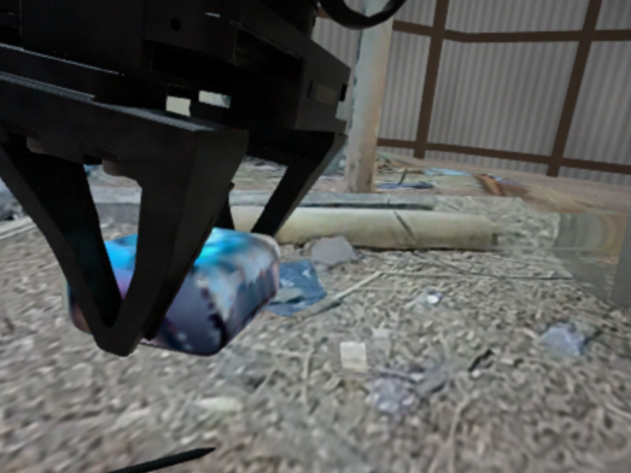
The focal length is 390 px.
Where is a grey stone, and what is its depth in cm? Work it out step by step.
Pixel: (341, 262)
Edge pixels: (311, 260), (353, 249)
Apparent size = √((353 - 311)² + (260 - 249)²) = 43 px
Real size ≈ 8.7 cm
Depth = focal length × real size / apparent size = 390 × 8.7 / 43 = 78.9 cm
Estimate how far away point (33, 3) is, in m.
0.081
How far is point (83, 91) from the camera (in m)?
0.076
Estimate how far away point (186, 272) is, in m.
0.108
